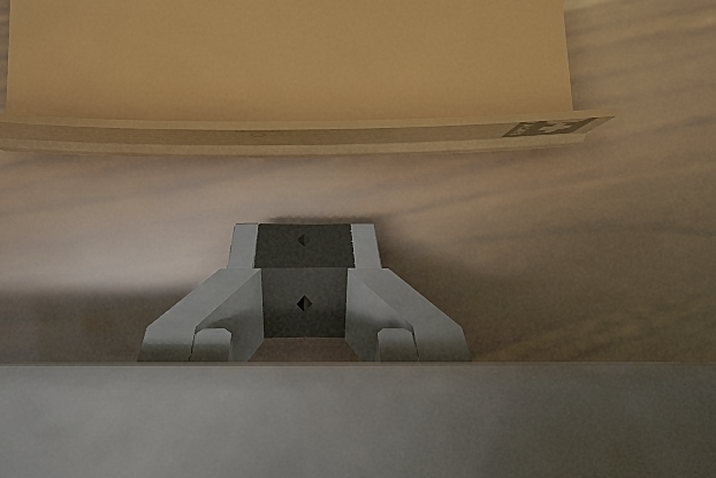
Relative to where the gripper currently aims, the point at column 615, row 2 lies 8.2 cm to the right and 3.9 cm up.
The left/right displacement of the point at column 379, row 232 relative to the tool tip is 1.9 cm to the right.
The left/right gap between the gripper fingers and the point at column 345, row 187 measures 1.0 cm to the right.
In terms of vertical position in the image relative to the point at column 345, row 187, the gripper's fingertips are further down.
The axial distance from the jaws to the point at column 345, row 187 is 2.5 cm.
